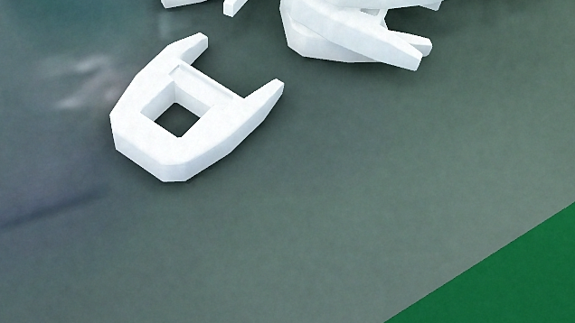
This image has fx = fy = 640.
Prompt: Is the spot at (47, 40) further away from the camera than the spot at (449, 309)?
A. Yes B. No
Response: A

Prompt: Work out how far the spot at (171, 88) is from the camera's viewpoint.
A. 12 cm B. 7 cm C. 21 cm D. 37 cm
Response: A

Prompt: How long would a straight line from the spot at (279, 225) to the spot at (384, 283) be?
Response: 2 cm

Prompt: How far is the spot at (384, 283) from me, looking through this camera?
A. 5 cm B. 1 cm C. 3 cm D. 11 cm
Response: D

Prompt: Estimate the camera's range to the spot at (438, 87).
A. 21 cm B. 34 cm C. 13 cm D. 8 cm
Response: C

